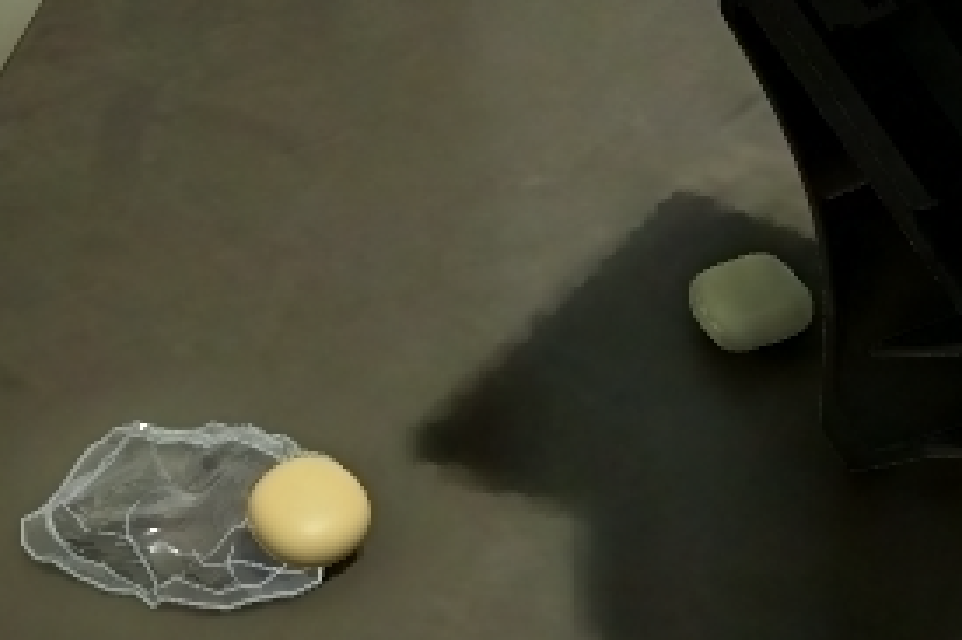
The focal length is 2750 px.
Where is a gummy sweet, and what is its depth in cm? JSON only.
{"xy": [295, 498], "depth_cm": 52.3}
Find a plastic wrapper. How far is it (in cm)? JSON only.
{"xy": [134, 494], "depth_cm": 52.9}
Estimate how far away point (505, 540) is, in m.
0.536
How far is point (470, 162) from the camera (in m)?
0.629
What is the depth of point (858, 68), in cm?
45.8
